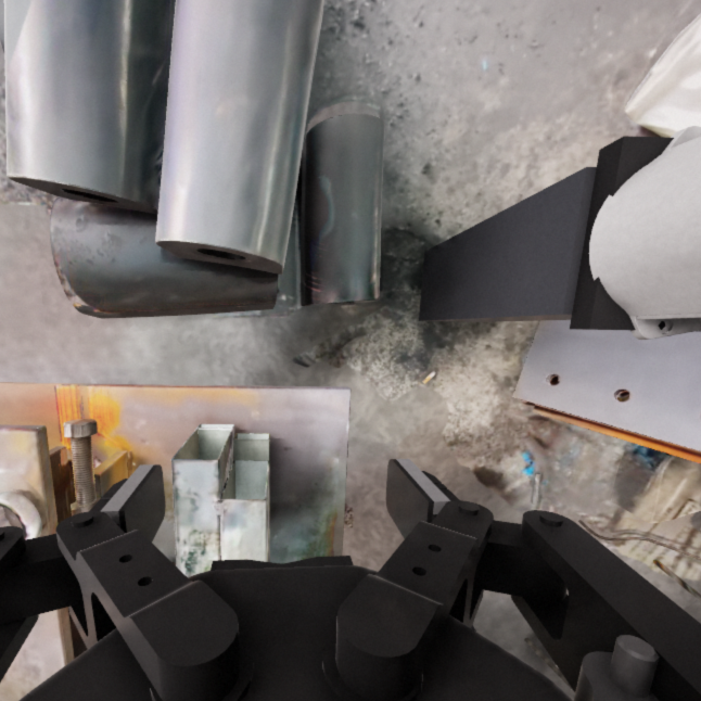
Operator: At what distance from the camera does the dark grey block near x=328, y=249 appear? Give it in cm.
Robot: 69.6
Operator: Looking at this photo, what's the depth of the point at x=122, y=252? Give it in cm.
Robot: 48.4
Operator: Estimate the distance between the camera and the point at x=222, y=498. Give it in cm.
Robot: 28.2
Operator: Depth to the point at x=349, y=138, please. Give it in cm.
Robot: 68.3
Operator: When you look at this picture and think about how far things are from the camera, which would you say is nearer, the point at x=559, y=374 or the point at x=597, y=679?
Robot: point at x=597, y=679
